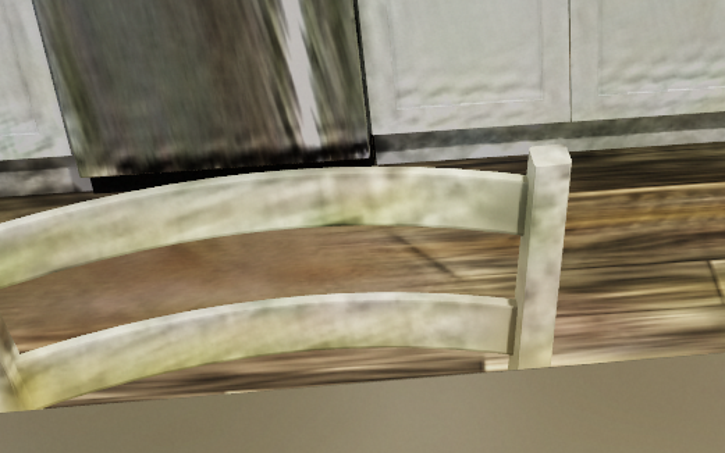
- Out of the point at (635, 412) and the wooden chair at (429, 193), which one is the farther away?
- Of the point at (635, 412) and the wooden chair at (429, 193), the one with the larger depth is the wooden chair at (429, 193).
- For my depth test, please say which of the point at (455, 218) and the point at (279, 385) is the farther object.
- Of the point at (455, 218) and the point at (279, 385), the one sitting further away is the point at (279, 385).
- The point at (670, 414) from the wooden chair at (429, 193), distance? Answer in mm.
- The distance from the point at (670, 414) to the wooden chair at (429, 193) is 291 mm.
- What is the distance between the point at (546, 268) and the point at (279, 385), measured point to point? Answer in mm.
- From the point at (546, 268) to the point at (279, 385) it is 1404 mm.
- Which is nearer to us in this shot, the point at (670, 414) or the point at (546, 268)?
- Between the point at (546, 268) and the point at (670, 414), the nearer to the camera turns out to be the point at (670, 414).
